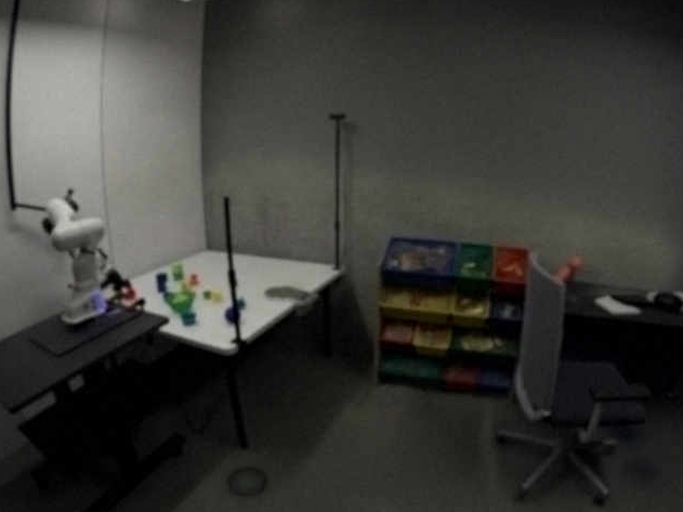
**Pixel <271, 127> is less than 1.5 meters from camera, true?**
No

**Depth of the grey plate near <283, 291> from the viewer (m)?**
2.09

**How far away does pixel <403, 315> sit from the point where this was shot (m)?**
2.21

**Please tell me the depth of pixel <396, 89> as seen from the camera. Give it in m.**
2.19

